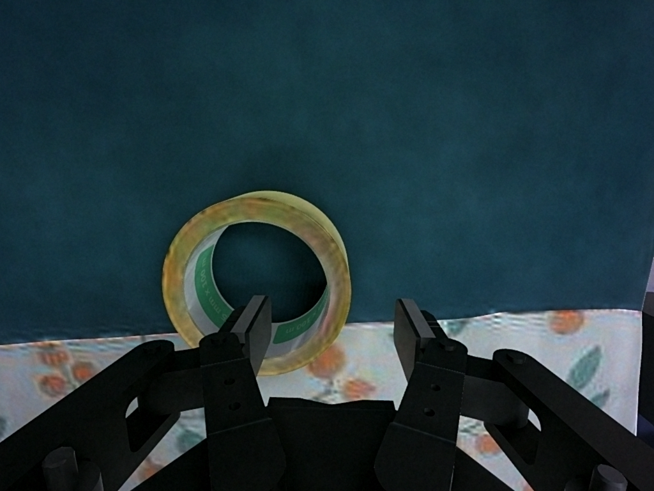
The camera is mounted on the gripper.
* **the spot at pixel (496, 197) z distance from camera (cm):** 21.1
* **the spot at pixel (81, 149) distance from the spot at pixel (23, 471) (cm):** 20.0
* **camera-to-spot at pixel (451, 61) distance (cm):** 19.4
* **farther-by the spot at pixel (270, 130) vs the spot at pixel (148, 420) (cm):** 10.3
